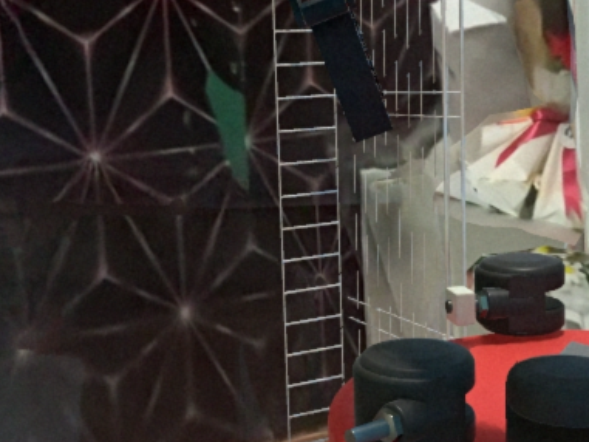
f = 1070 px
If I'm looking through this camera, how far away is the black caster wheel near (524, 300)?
60.8 cm.
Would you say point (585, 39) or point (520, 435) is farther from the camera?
Point (585, 39).
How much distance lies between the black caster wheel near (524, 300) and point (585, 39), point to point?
107.0 cm.
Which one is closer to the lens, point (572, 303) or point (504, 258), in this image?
Point (504, 258).
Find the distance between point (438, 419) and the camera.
43.6 cm.
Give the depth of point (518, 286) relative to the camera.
60.7 cm.
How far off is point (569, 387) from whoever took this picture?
40.9 cm.
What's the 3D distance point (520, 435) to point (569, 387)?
3.4 cm.
